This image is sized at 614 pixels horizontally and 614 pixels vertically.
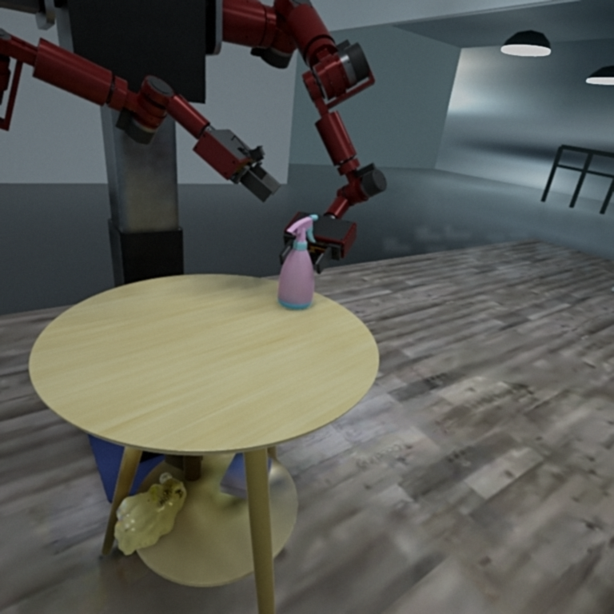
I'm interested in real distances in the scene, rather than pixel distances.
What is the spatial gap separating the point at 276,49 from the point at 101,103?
0.590 meters

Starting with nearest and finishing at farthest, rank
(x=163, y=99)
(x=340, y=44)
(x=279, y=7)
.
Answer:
1. (x=163, y=99)
2. (x=340, y=44)
3. (x=279, y=7)

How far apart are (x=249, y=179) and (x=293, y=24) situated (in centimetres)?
52.1

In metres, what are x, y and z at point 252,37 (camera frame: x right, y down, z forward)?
(-0.142, -0.700, 1.055)

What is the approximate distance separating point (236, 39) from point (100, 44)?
352mm

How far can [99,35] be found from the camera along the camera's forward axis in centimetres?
83.3

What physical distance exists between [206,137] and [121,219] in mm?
422

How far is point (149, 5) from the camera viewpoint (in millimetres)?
860

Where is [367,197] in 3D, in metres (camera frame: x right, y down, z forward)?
(0.150, -0.273, 1.007)

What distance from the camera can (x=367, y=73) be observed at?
944mm

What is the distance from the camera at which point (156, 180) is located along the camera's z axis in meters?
1.024

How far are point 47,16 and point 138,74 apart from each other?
0.179 meters

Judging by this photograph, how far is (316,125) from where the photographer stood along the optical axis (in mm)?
979

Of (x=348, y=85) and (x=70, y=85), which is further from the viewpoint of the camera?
(x=348, y=85)

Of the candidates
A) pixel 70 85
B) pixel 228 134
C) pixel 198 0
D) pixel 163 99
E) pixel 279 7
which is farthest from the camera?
pixel 279 7

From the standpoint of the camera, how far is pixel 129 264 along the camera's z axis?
1061 mm

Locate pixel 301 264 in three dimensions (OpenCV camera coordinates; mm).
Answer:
(-11, -90, 851)

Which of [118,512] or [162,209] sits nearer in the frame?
[118,512]

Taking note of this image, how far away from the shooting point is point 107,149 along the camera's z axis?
1.015 m

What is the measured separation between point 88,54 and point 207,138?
14.19 inches

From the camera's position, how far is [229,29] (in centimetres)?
101.2

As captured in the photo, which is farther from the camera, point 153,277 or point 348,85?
point 153,277

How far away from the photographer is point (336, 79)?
0.928 metres
